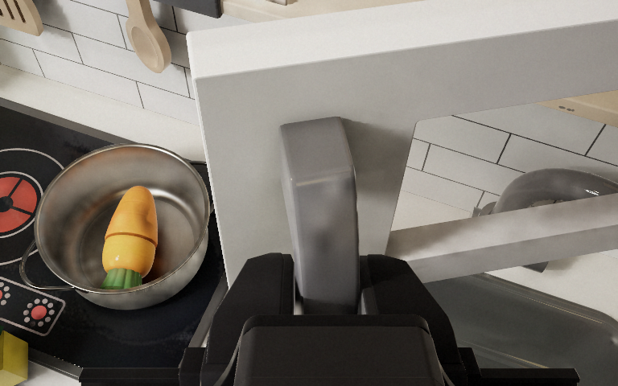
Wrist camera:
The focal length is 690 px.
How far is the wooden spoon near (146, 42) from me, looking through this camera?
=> 19.3 inches.
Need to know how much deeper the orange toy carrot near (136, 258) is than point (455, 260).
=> 10.3 inches.
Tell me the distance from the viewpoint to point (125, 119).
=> 23.4 inches.
